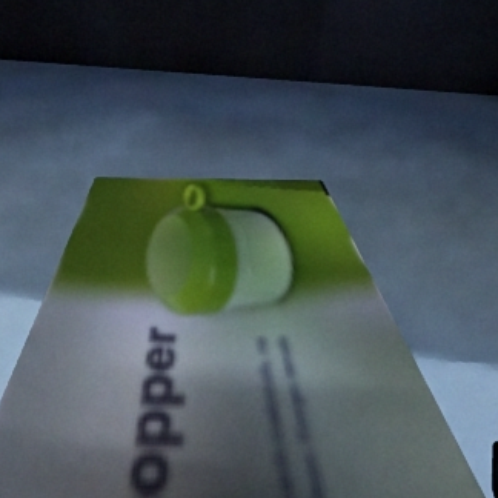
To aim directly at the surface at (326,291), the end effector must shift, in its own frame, up.
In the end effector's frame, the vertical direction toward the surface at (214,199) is up.
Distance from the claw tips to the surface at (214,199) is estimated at 7.4 cm.
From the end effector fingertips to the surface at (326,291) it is 4.3 cm.
